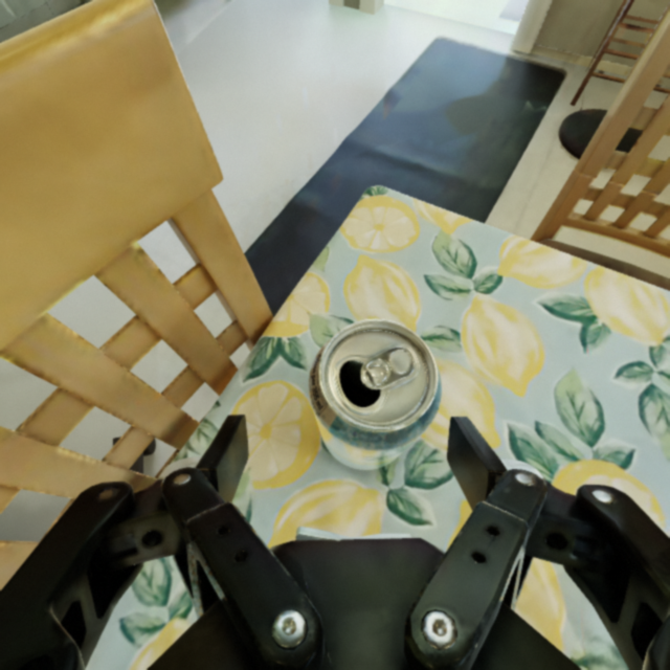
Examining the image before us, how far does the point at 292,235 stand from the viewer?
1308 mm

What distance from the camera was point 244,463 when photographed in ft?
0.479

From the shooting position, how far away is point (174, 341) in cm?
26.0

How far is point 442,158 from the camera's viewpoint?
1.463 metres

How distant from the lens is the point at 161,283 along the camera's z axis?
0.761ft

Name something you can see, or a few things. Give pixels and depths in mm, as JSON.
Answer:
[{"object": "drink can", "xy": [381, 396], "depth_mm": 160}, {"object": "chair", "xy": [616, 124], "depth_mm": 530}]

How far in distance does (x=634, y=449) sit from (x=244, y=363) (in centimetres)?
30.3

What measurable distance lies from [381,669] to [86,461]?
256 mm

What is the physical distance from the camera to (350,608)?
0.070 m

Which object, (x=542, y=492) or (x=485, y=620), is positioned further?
(x=542, y=492)

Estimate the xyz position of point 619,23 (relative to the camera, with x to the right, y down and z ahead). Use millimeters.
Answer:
(1069, -1171, 1335)

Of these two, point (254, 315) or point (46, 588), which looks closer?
point (46, 588)

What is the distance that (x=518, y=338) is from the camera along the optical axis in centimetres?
29.8

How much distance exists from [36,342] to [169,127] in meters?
0.136

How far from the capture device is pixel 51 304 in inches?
7.45

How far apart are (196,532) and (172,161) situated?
0.194 meters

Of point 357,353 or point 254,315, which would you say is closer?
point 357,353

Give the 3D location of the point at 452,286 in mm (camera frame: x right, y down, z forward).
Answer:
(107, -44, 323)
